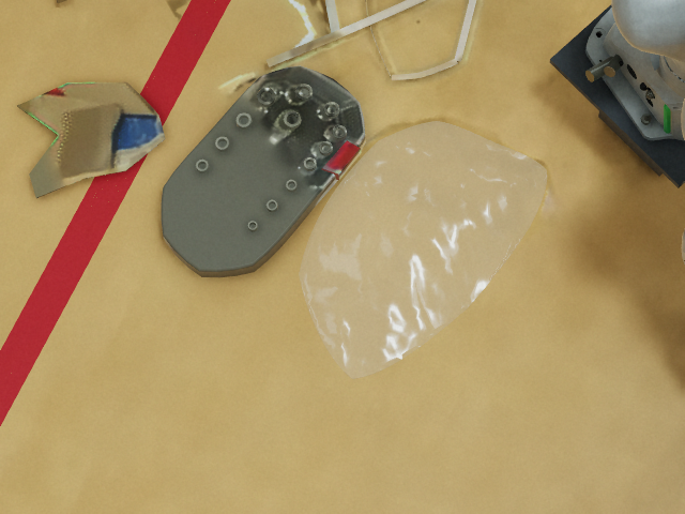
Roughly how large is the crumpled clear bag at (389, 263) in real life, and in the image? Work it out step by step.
Physical size: about 36.2 cm
Edge pixels: (324, 345), (488, 140)
Size in the image = sqrt((488 - 324)^2 + (345 - 140)^2) = 263 px
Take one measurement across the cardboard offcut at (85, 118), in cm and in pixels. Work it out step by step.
Physical size: about 14.0 cm
Edge pixels: (75, 82), (103, 175)
Size in the image = sqrt((103 - 75)^2 + (175 - 82)^2) = 97 px
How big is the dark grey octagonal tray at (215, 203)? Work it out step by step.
Physical size: about 32.7 cm
Edge pixels: (181, 261), (339, 83)
Size in the image = sqrt((339 - 181)^2 + (261 - 83)^2) = 238 px
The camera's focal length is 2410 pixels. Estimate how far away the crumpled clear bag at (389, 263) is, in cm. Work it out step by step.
Depth = focal length * physical size / size in the image = 2410 * 36.2 / 263 = 331.7 cm
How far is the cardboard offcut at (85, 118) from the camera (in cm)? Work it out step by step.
Depth = focal length * physical size / size in the image = 2410 * 14.0 / 97 = 347.8 cm
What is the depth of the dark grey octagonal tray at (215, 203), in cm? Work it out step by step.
Depth = focal length * physical size / size in the image = 2410 * 32.7 / 238 = 331.1 cm
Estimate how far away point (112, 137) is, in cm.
331.2
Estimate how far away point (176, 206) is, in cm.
325.7
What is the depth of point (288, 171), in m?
3.263
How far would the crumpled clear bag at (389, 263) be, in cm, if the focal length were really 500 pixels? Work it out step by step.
Depth = focal length * physical size / size in the image = 500 * 36.2 / 263 = 68.8 cm
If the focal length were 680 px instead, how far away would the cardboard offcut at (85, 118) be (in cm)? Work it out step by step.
Depth = focal length * physical size / size in the image = 680 * 14.0 / 97 = 98.1 cm
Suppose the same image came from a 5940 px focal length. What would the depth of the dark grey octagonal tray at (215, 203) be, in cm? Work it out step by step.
Depth = focal length * physical size / size in the image = 5940 * 32.7 / 238 = 816.1 cm
